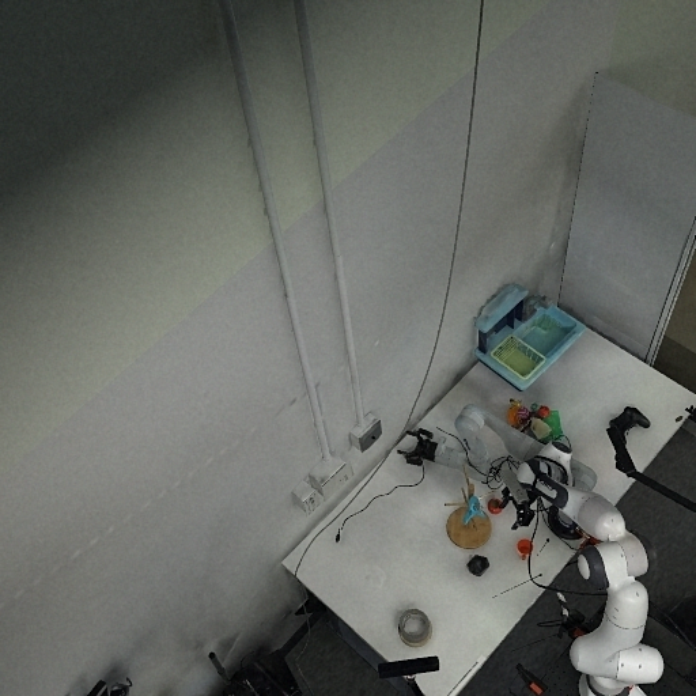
Query: Would you say the dish rack insert at (511, 358) is behind the silver duct tape roll at (409, 639), depth-wise, from the camera's view?
Result: yep
Query: Work out how far the black game controller at (634, 413) is from the camera's viewpoint. Measure in centimeters. Roughly is fine. Spell it out.
Result: three hundred forty-nine centimetres
Query: What's nearer the camera in this picture, the point at (341, 267) or the point at (683, 239)?
Result: the point at (341, 267)
